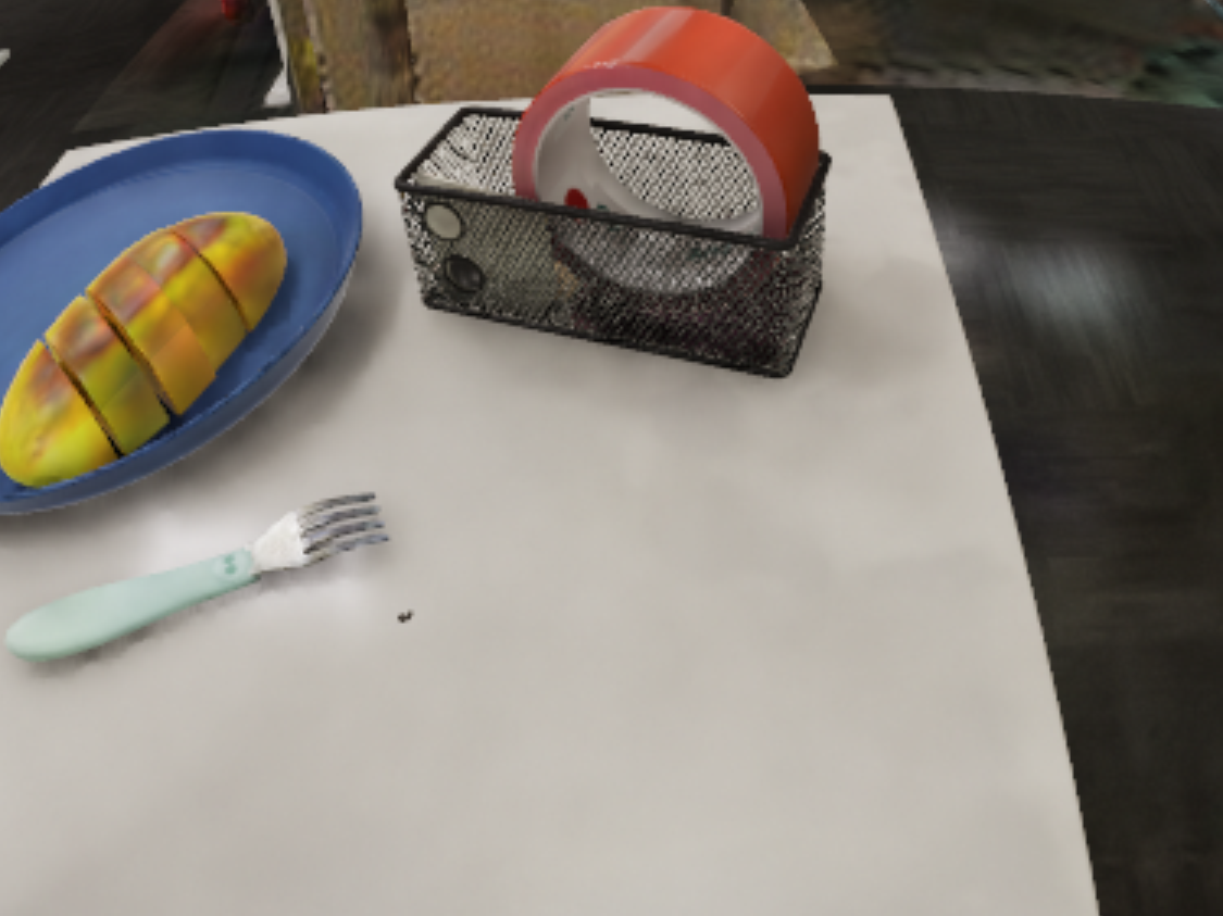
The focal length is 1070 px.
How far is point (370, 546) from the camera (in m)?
0.330
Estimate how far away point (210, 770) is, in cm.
27.6
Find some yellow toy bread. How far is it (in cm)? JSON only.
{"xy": [154, 308], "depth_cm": 35.9}
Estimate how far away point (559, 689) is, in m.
0.294
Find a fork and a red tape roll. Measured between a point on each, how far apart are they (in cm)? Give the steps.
Fork: pixel (161, 591), depth ≈ 31.0 cm
Red tape roll: pixel (777, 122), depth ≈ 32.6 cm
Difference in the image plane ≈ 24.6 cm
Depth difference = 32.6 - 31.0 = 1.6 cm
Distance = √(difference in the image plane² + depth difference²) = √(24.6² + 1.6²) = 24.7 cm
